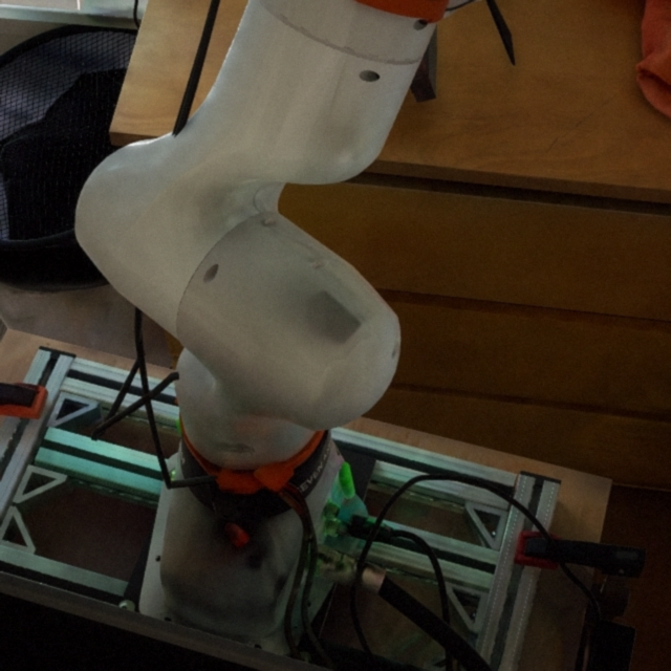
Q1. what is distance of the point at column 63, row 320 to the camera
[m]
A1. 1.93 m

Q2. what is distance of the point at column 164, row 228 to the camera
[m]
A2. 0.85 m

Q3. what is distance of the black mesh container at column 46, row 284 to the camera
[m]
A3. 1.79 m

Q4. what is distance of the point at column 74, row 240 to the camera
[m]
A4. 1.89 m

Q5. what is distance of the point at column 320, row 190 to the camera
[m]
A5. 1.44 m

